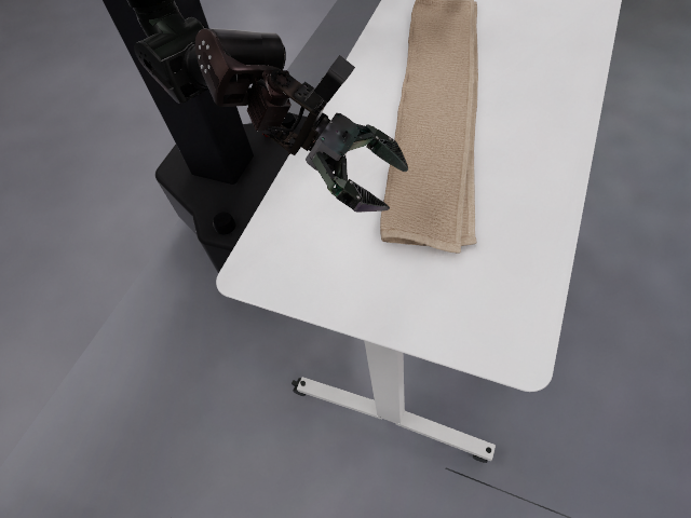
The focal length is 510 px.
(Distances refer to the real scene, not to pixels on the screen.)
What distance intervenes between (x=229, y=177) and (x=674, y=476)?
1567mm

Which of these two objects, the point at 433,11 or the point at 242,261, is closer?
the point at 242,261

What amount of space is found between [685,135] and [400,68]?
1501mm

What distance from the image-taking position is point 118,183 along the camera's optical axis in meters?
2.209

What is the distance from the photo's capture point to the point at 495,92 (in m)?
1.151

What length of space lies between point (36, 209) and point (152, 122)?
0.642 metres

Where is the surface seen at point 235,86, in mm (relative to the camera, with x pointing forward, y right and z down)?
(749, -160, -252)

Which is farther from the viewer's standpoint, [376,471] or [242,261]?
[376,471]

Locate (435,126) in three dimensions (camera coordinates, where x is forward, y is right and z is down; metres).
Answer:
(1.091, 0.192, -0.282)

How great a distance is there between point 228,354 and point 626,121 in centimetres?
185.9

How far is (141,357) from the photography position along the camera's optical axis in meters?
1.739

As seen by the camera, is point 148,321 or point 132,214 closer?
point 148,321

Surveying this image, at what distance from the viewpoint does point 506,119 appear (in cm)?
110.0

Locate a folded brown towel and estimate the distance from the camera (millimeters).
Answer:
(433,86), 1166 millimeters

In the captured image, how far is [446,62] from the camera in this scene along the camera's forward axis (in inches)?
47.51

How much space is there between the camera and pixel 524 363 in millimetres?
801

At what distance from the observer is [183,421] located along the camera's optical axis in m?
1.603

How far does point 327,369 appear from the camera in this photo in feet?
5.430
